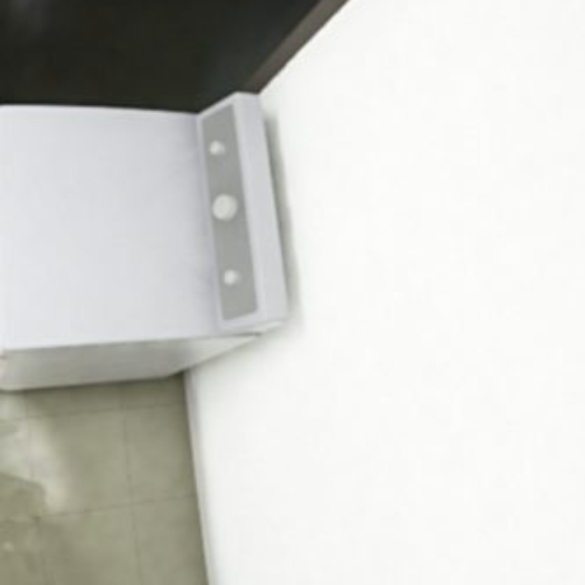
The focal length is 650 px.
the white dryer near (176, 229) distance from viewpoint:
176 cm
depth excess of the spot at (146, 506) over the spot at (577, 158):
139 cm
the spot at (238, 454) camera distance:
221 cm
the spot at (338, 85) vs the spot at (452, 580) nearer:
The spot at (452, 580)
3D distance between the spot at (243, 577) and the white dryer near (176, 229):
129 cm
the spot at (243, 577) camera range:
218 cm
the spot at (243, 352) distance to camera:
216 cm
